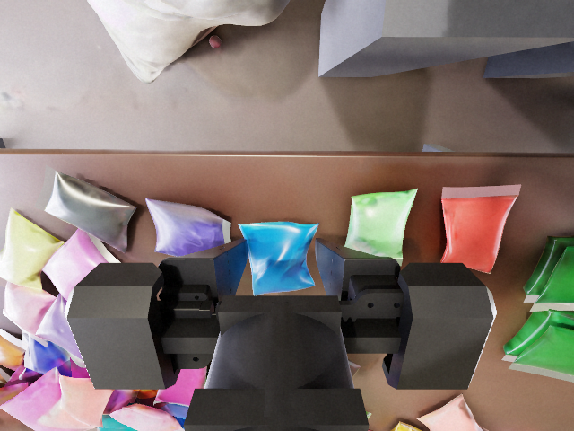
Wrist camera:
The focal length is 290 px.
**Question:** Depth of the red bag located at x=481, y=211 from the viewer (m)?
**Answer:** approximately 0.23 m

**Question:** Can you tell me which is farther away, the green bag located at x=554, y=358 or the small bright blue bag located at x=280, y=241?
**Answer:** the green bag

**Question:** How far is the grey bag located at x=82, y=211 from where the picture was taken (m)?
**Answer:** approximately 0.23 m

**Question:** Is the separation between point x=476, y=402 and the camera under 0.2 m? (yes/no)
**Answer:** no

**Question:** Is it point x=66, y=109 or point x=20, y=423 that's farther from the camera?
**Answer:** point x=66, y=109

